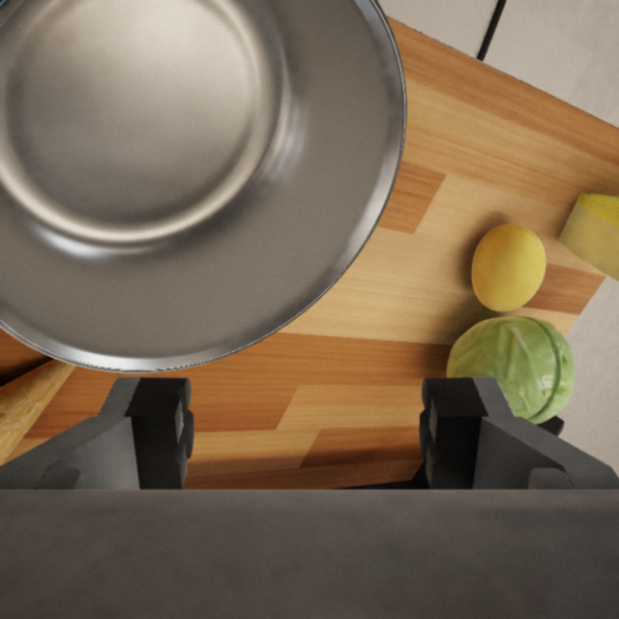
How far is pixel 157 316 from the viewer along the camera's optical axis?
22.5 centimetres

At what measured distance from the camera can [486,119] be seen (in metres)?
0.292

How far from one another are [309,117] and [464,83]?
0.078 meters

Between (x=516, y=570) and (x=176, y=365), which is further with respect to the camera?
(x=176, y=365)

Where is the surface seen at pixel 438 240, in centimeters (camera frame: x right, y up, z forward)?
(6.0, 3.2, 32.2)

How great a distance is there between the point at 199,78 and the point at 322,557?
0.170m

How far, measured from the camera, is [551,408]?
338 mm

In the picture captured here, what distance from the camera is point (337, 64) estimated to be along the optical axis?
211mm

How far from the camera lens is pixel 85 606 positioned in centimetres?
7.7

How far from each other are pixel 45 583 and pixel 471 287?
0.303 m

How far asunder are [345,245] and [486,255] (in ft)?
0.406

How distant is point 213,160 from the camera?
0.235 meters

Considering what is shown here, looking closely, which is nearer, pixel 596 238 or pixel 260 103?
pixel 260 103

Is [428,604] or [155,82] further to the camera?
[155,82]

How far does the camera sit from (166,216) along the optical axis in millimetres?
240

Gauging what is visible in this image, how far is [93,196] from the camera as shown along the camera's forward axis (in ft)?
0.727

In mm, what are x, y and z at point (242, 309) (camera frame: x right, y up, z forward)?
(-22, 0, 230)
